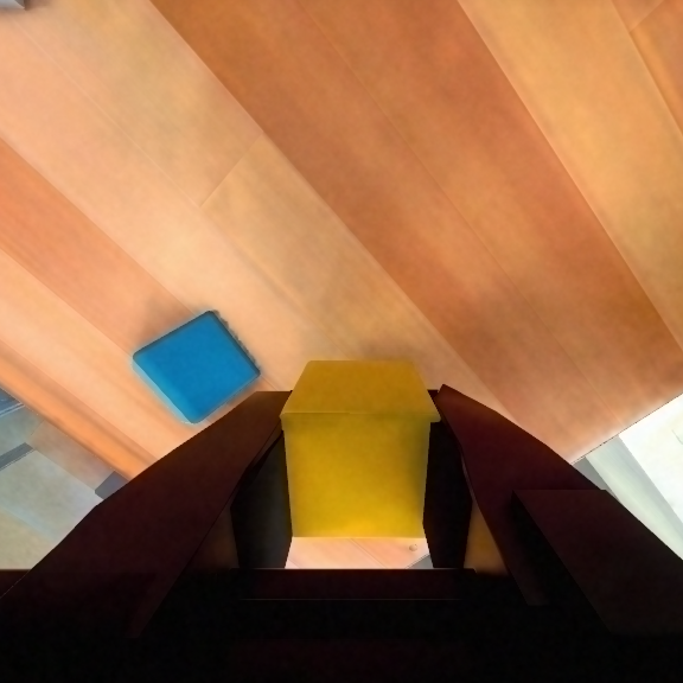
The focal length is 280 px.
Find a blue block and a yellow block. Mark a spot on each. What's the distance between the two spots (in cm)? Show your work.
Blue block: at (185, 357), depth ≈ 9.2 cm
Yellow block: at (372, 407), depth ≈ 5.3 cm
Offset across the image ≈ 5.9 cm
Depth offset = 9.2 − 5.3 = 3.9 cm
Distance = √(offset across the image² + depth offset²) = √(5.9² + 3.9²) = 7.1 cm
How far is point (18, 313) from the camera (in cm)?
10.2
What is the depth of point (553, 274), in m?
0.095
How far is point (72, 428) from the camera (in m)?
0.115
